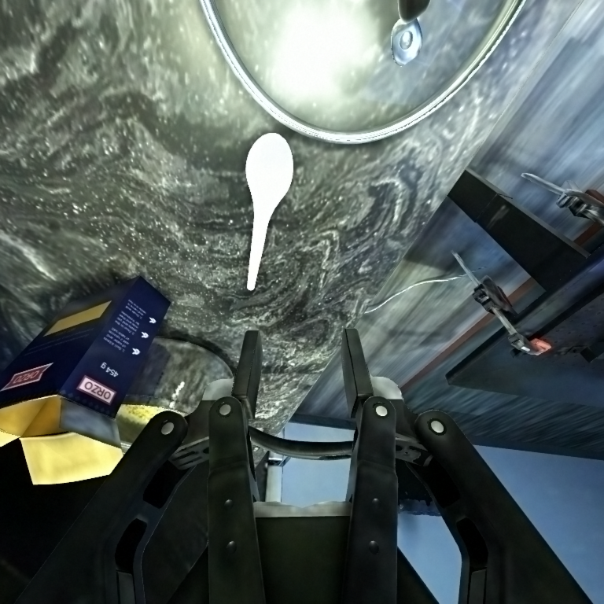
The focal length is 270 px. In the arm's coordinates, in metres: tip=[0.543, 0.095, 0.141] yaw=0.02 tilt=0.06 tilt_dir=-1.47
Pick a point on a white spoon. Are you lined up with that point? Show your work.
White spoon: pixel (260, 167)
Going straight down, the gripper lands at: (301, 223)
Offset right in the image: about -0.030 m
Offset up in the image: about 0.047 m
Image right, in the arm's axes = (cos(yaw), sin(yaw)) = (cos(0.02), sin(0.02)) = (1.000, 0.020)
Image up, in the arm's axes = (-sin(yaw), cos(yaw)) = (-0.020, 1.000)
Move = offset right * image right + offset up * image up = -0.030 * (1.000, 0.020) + 0.047 * (-0.020, 1.000) = (-0.031, 0.046) m
Target = tip + move = (0.543, 0.095) + (-0.031, 0.046) = (0.512, 0.141) m
Distance to move = sqrt((-0.031)^2 + 0.046^2) = 0.055 m
Lined up (within 0.02 m)? 0.055 >= 0.02, so no
